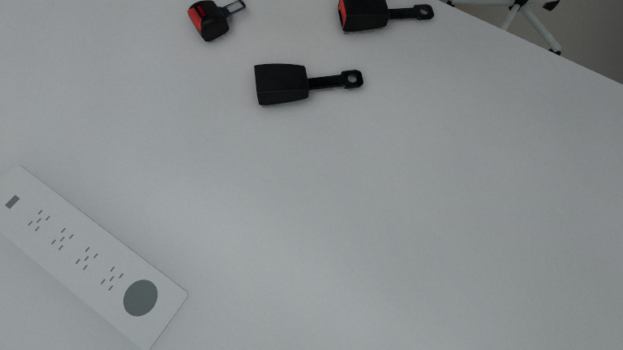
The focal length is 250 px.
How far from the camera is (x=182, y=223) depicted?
0.314 m

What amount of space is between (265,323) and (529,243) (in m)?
0.339

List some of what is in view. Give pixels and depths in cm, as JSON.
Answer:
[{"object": "black buckle tongue clip", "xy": [215, 19], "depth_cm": 37.0}, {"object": "black buckle receiver", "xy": [278, 80], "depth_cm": 33.7}]

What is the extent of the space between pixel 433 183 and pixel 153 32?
486mm

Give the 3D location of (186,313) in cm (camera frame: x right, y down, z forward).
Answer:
(-14.5, 16.1, 28.6)

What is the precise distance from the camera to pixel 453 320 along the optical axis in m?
0.287

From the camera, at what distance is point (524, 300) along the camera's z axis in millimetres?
294

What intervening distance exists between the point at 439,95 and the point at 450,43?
0.331 feet

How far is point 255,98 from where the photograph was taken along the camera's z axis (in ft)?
1.198

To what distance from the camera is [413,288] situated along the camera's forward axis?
296mm

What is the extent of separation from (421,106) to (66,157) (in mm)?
502

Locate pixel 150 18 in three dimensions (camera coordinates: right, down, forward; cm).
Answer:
(-26.3, -25.7, 40.4)

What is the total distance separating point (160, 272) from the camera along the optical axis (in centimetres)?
29.6

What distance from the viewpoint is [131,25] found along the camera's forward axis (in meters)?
0.400

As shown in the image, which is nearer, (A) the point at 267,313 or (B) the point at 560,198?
(A) the point at 267,313

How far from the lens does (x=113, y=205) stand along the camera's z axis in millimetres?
320

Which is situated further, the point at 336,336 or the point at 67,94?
the point at 67,94
